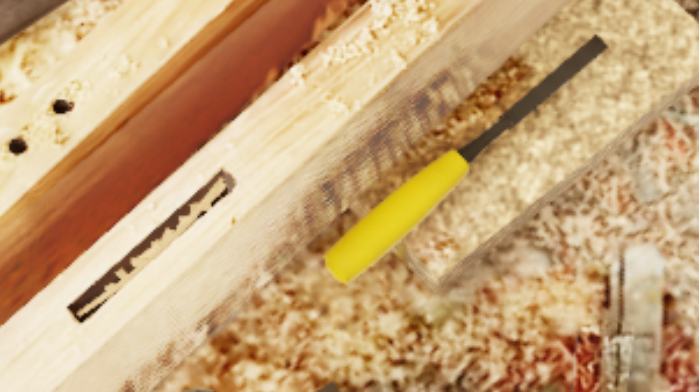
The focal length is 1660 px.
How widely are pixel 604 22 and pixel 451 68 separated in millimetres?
151

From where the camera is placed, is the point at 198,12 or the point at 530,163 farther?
the point at 530,163

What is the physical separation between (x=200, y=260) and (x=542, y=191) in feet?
0.850

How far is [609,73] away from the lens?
1066 millimetres

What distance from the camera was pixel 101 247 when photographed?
0.878 metres

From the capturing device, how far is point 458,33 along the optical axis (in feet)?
3.049

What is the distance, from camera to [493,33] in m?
0.990

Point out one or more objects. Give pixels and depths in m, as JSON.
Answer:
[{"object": "narrow chisel", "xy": [347, 260], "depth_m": 1.008}, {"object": "speckled support board", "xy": [514, 186], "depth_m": 1.045}]

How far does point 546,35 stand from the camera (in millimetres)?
1074

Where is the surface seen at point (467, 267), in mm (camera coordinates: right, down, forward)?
(76, 47, 1074)

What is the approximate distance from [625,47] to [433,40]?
211mm

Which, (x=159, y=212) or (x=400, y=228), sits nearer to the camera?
(x=159, y=212)

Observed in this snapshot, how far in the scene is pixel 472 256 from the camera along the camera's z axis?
1049 millimetres

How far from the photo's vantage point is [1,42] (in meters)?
1.109

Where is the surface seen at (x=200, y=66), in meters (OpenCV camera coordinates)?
(-0.082, -0.073, 0.933)

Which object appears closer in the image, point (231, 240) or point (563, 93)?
point (231, 240)

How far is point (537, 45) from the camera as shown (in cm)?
107.2

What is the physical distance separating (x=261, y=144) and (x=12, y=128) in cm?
13.1
